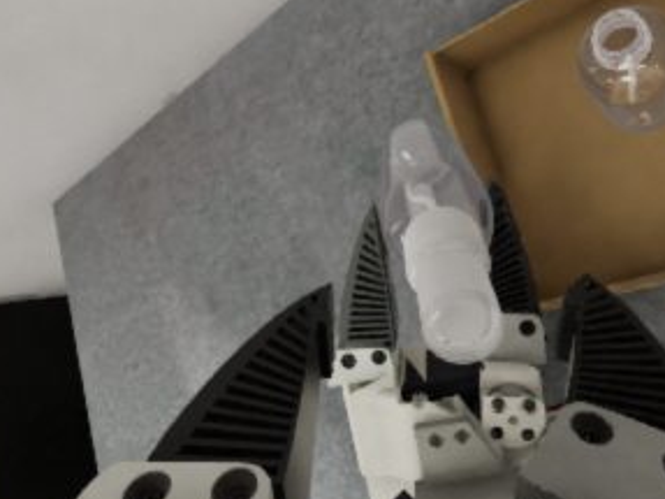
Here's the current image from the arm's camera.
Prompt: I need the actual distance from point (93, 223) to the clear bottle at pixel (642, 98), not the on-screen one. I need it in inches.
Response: approx 22.2 in

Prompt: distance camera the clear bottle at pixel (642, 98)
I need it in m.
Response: Maybe 0.165 m.

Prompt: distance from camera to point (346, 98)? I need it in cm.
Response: I'd estimate 35.3 cm.

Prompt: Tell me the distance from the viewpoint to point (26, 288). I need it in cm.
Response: About 98.3 cm from the camera.

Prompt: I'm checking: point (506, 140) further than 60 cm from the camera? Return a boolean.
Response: false

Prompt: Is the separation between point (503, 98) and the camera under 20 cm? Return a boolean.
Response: false

